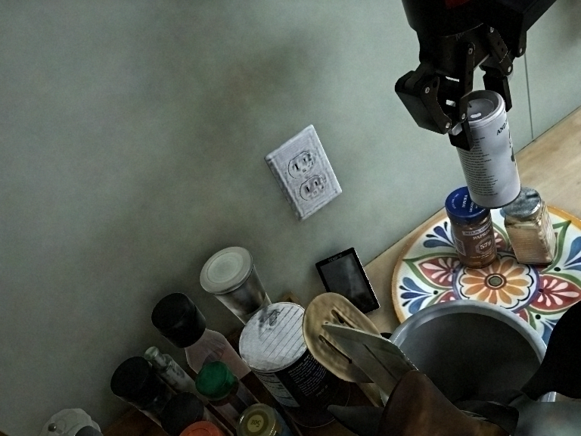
### Depth to the paprika jar located at (475, 229), please. I need it in metres. No need to be exact.
The camera is 0.67 metres from the paprika jar located at (475, 229).

### For the spot at pixel (409, 302) and the white spice shaker located at (493, 163), which is farther from the camera?
The spot at pixel (409, 302) is farther.

### Tell me if the spatula located at (383, 362) is farther away than the spot at pixel (528, 188). True or false?
false

### How far is the spatula located at (383, 362) from the white spice shaker located at (493, 163) (metres)? No need to be exact.
Just about 0.23 metres.

### Is it the case that the spot at pixel (159, 227) lies farther from the camera than the spot at pixel (197, 18)? True or false?
true

### Which is more close to camera, the spot at pixel (498, 189) or the spot at pixel (357, 175)?
The spot at pixel (498, 189) is the nearer one.

### I'd like the distance from the camera to the spot at pixel (328, 392). I need it in metres. No need to be exact.
The spot at pixel (328, 392) sits about 0.62 metres away.

